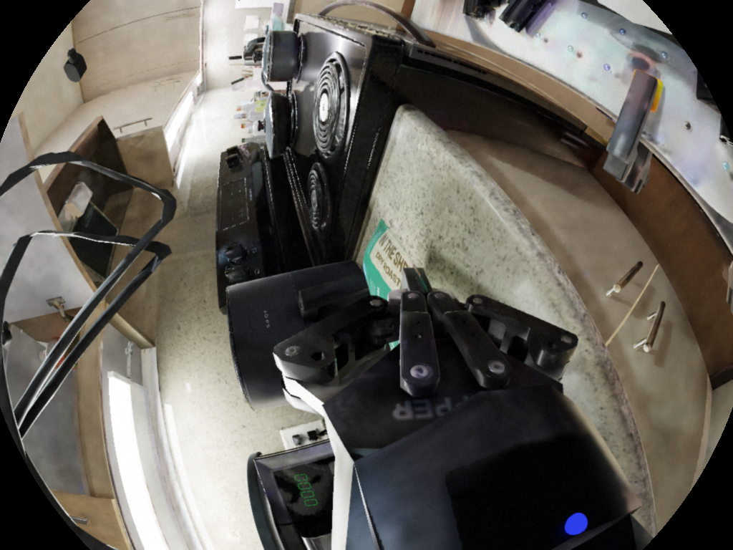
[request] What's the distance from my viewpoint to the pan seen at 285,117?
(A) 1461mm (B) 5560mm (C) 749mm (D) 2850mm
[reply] C
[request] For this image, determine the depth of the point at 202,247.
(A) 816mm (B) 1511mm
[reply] A
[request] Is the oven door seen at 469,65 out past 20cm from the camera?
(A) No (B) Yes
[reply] B
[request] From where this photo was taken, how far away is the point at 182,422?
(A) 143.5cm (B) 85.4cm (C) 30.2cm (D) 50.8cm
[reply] D
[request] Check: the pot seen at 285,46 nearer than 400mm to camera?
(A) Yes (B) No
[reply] B
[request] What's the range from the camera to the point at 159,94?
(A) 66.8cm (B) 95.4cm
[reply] B
